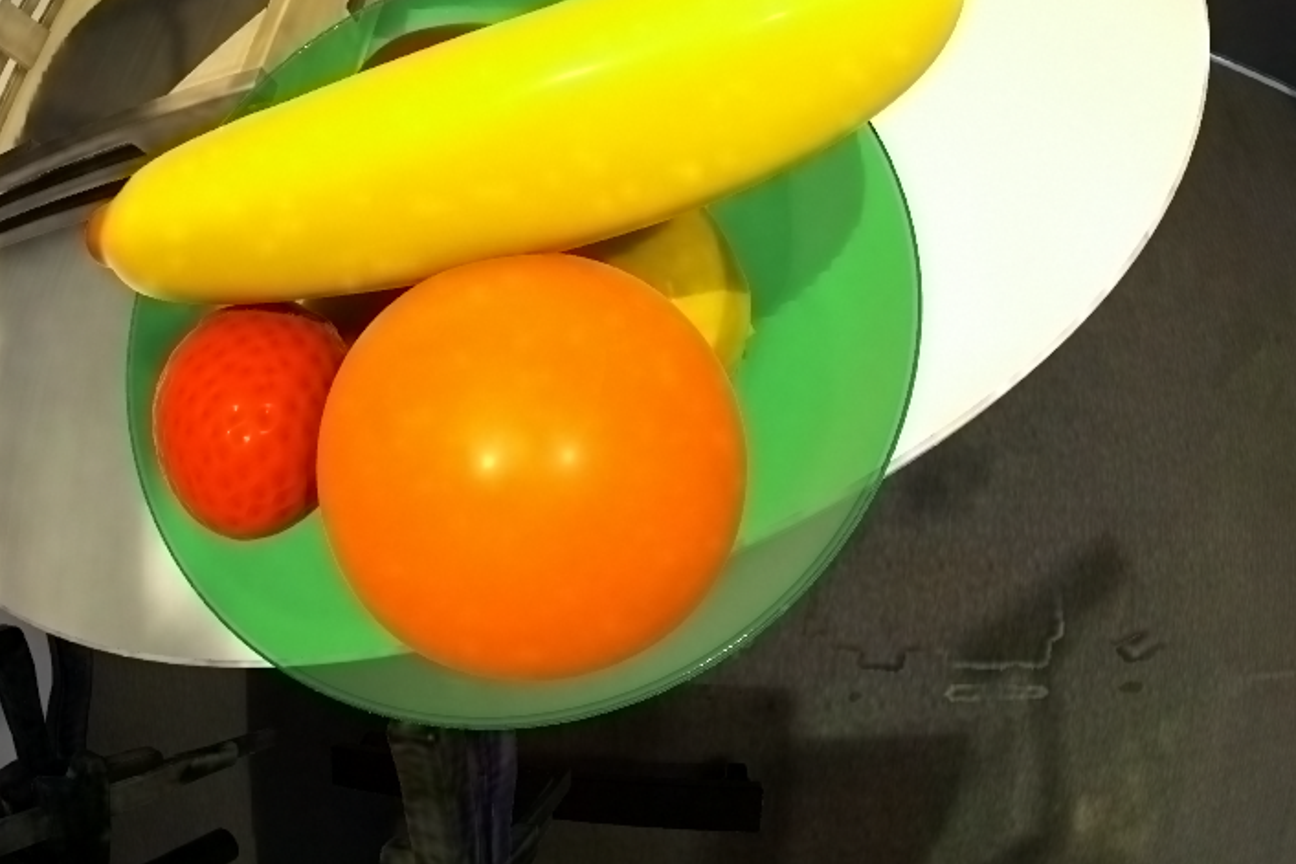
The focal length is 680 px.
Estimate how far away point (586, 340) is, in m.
0.08
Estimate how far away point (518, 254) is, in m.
0.09
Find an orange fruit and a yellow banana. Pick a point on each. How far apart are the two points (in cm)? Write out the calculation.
Orange fruit: pixel (604, 518), depth ≈ 8.1 cm
Yellow banana: pixel (454, 134), depth ≈ 7.4 cm
Offset across the image ≈ 5.2 cm
Depth offset = 8.1 - 7.4 = 0.7 cm
Straight-line distance = √(offset across the image² + depth offset²) = √(5.2² + 0.7²) = 5.2 cm
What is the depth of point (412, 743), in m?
0.18
